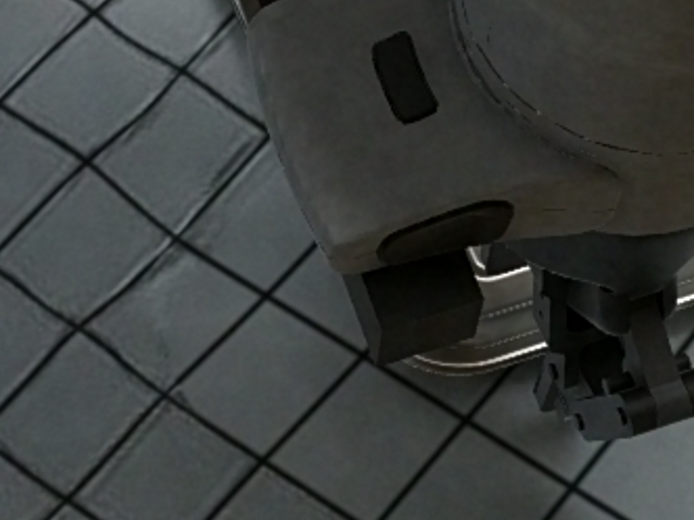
Input: How far back from the lens is point x=116, y=203?
Output: Close to 81 centimeters.
Input: Point x=592, y=410 vs point x=67, y=343, which is nearer the lens?
Output: That's point x=592, y=410.
Input: Camera distance of point x=295, y=343?
Output: It's 78 centimeters away.
Input: For this image, determine the depth of point x=86, y=416.
Output: 77 centimeters, roughly.
